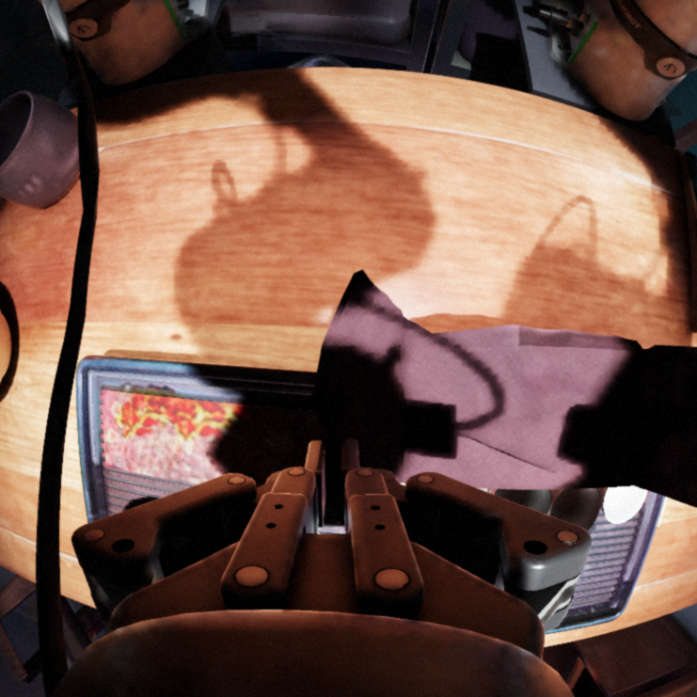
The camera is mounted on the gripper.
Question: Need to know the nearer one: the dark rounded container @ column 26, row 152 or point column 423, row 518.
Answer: Point column 423, row 518

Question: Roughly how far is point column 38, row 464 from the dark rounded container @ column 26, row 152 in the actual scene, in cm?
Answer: 37 centimetres

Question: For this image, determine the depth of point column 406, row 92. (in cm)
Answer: 34 centimetres

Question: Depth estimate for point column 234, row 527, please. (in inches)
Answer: 4 inches

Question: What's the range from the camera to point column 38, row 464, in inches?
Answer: 14 inches

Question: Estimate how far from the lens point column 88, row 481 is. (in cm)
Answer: 30 centimetres

